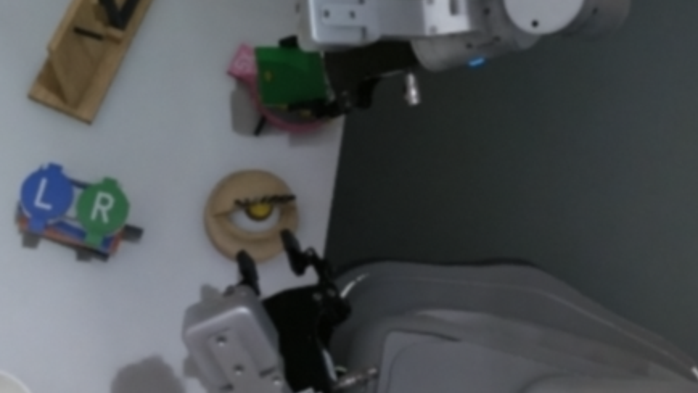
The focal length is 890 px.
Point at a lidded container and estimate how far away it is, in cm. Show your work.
Pixel: (92, 203)
Opposite edges: (21, 192), (126, 218)
Size in pixels = √((126 − 21)² + (218 − 192)²) = 108 px
Physical size ≈ 9.1 cm
Distance from the camera = focal length × physical size ÷ size in pixels = 890 × 9.1 ÷ 108 = 75.0 cm
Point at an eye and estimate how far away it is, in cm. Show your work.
Pixel: (222, 226)
Opposite edges: (217, 251), (284, 183)
Size in pixels = √((284 − 217)² + (251 − 183)²) = 95 px
Physical size ≈ 8.8 cm
Distance from the camera = focal length × physical size ÷ size in pixels = 890 × 8.8 ÷ 95 = 82.4 cm
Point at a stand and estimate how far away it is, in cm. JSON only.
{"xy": [95, 8], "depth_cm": 89.3}
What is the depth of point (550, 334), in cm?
142.9
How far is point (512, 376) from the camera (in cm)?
129.7
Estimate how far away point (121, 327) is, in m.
0.788
